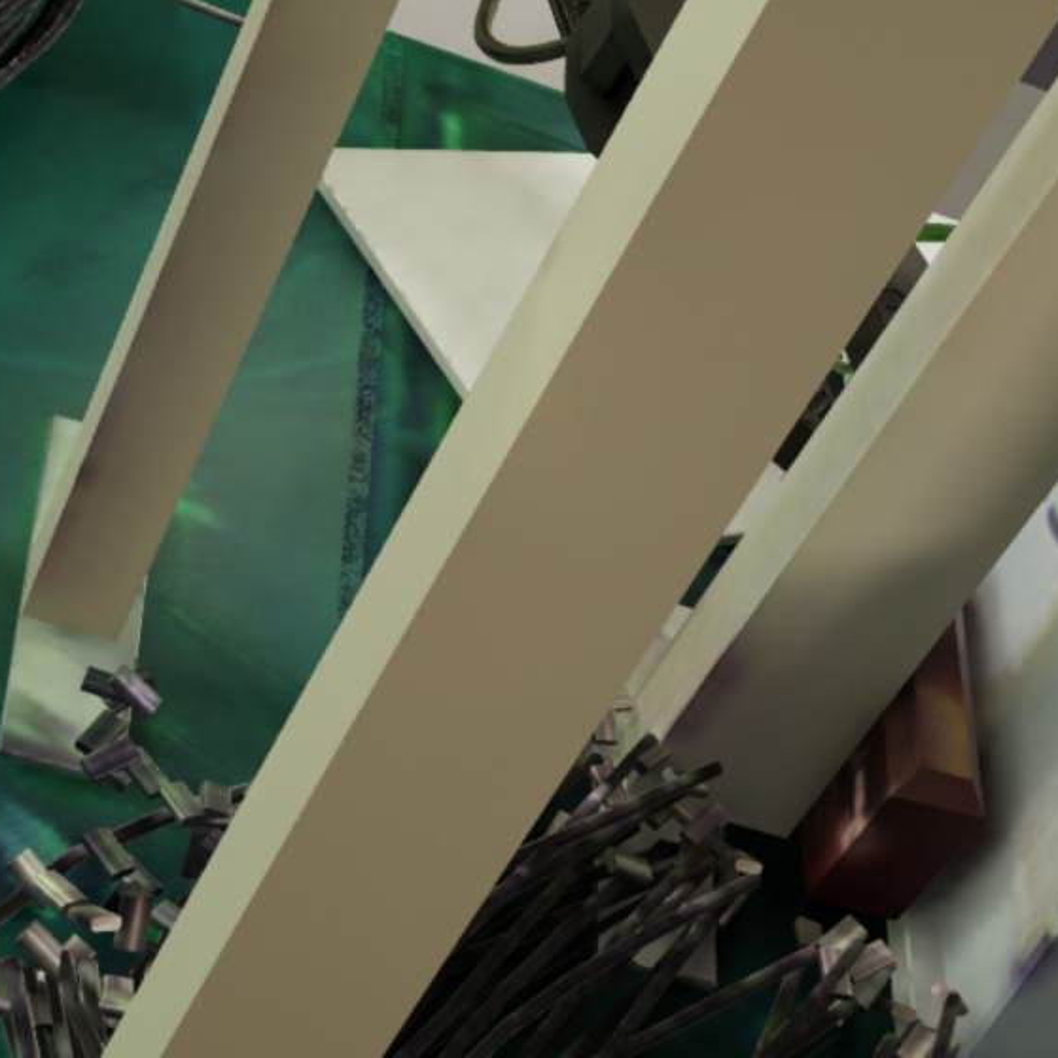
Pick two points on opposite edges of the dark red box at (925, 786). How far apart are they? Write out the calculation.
Real size: about 4.2 cm
Opposite edges: (863, 739), (978, 826)
Apparent size = sqrt((978 - 863)^2 + (826 - 739)^2) = 144 px
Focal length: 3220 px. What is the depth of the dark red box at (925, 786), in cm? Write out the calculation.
Distance from the camera = focal length * real size / apparent size = 3220 * 4.2 / 144 = 93.9 cm
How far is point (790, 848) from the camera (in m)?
0.962
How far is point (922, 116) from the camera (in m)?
0.376
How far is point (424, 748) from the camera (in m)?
0.450
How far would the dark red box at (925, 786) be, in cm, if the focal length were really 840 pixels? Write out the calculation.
Distance from the camera = focal length * real size / apparent size = 840 * 4.2 / 144 = 24.5 cm
